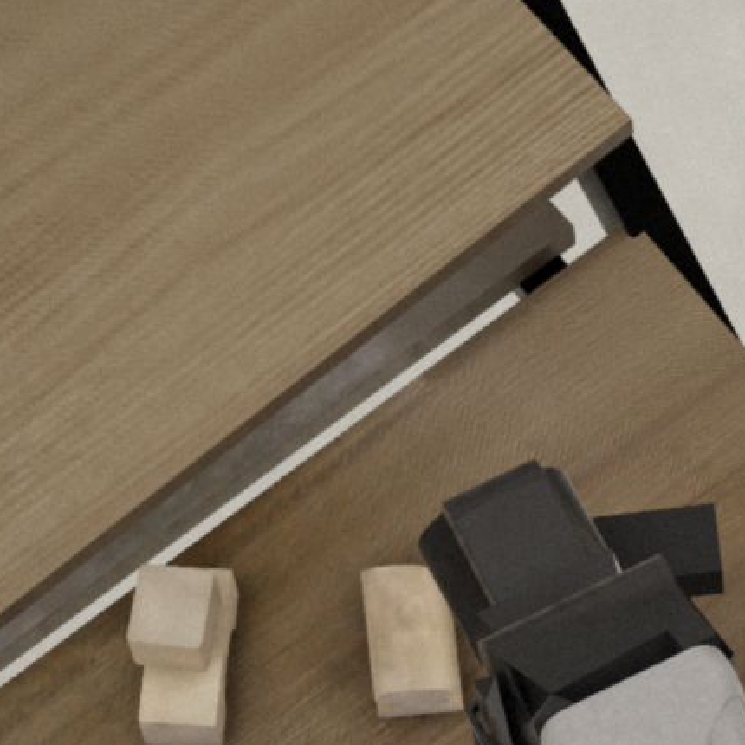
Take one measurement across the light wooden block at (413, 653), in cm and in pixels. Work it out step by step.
Real span ≈ 5.6 cm
Endpoints: (403, 564), (420, 713)
Span in pixels = √((420 - 403)² + (713 - 564)²) = 150 px
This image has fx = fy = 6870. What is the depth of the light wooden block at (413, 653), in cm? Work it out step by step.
Distance from the camera = focal length · real span / span in pixels = 6870 · 5.6 / 150 = 256.5 cm
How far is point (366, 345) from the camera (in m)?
2.621
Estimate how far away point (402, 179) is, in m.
2.497
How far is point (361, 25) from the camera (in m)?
2.517
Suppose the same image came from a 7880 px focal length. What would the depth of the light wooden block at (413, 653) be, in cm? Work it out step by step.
Distance from the camera = focal length · real span / span in pixels = 7880 · 5.6 / 150 = 294.2 cm
